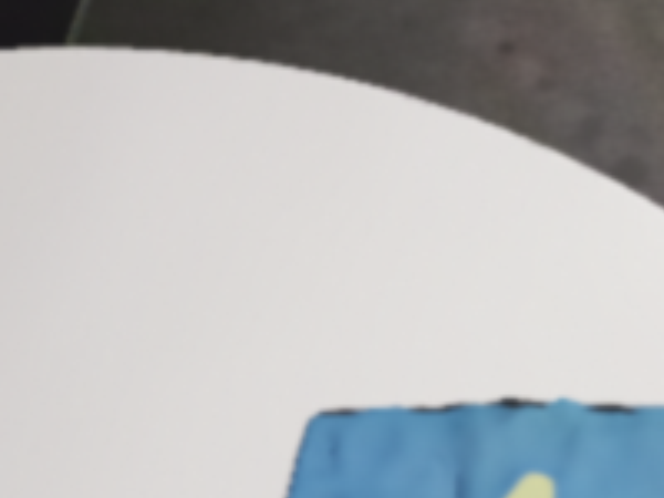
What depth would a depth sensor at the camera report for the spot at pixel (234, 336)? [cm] approx. 37.9cm
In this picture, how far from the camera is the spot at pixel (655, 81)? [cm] approx. 125.5cm
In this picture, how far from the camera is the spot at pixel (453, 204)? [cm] approx. 38.5cm
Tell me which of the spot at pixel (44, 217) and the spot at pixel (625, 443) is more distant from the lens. the spot at pixel (44, 217)
